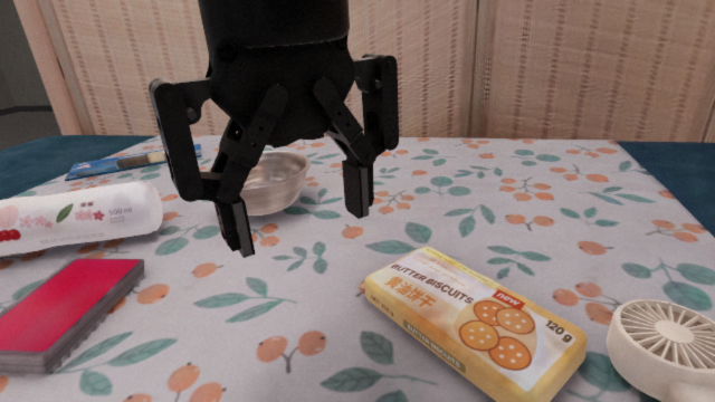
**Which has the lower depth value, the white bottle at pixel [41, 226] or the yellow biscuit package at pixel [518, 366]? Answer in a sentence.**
Out of the white bottle at pixel [41, 226] and the yellow biscuit package at pixel [518, 366], closest to the camera is the yellow biscuit package.

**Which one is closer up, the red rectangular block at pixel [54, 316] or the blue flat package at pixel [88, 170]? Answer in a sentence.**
Looking at the red rectangular block at pixel [54, 316] and the blue flat package at pixel [88, 170], what sits nearer the lens is the red rectangular block.

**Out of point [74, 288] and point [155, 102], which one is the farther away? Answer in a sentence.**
Of point [74, 288] and point [155, 102], the one with the larger depth is point [74, 288].

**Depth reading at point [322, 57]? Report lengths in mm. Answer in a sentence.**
The camera sees point [322, 57] at a depth of 215 millimeters.

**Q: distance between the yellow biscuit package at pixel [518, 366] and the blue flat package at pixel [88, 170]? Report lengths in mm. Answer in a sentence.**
A string stretched from the yellow biscuit package at pixel [518, 366] to the blue flat package at pixel [88, 170] would measure 724 millimeters.

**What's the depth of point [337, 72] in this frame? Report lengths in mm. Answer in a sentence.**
The distance between the lens and point [337, 72] is 223 millimeters.

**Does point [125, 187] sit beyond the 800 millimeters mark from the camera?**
no

